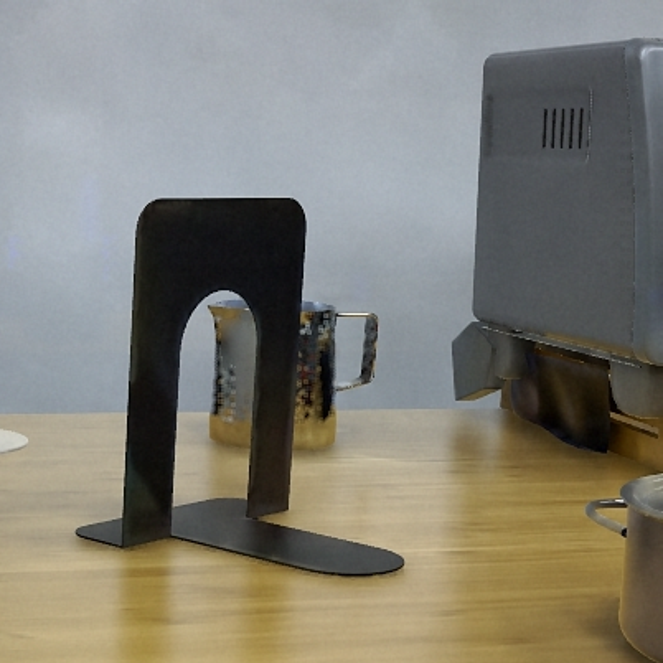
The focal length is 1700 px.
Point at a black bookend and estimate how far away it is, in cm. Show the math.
Pixel: (175, 272)
Endpoints: (238, 553), (283, 197)
Size in the image = sqrt((283 - 238)^2 + (553 - 197)^2) = 359 px
Real size: about 17.0 cm
Depth = focal length * real size / size in the image = 1700 * 17.0 / 359 = 80.5 cm
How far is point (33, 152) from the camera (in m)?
1.278
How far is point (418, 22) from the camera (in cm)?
135.6
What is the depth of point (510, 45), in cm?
138.3
